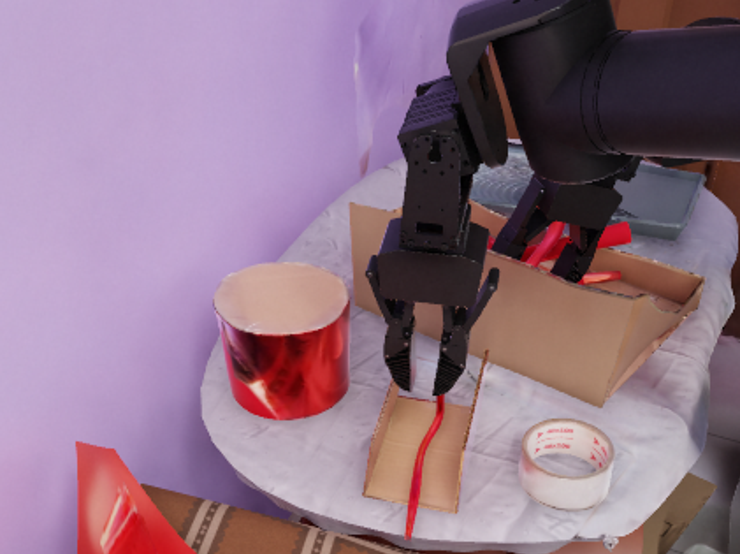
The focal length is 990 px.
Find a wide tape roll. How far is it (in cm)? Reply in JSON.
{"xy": [577, 437], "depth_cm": 97.2}
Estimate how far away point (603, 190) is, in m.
1.031
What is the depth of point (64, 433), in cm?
99.1
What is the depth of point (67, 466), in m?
1.013
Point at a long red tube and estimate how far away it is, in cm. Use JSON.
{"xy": [413, 512], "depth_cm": 92.3}
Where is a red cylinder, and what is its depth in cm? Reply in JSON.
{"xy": [264, 352], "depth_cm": 99.2}
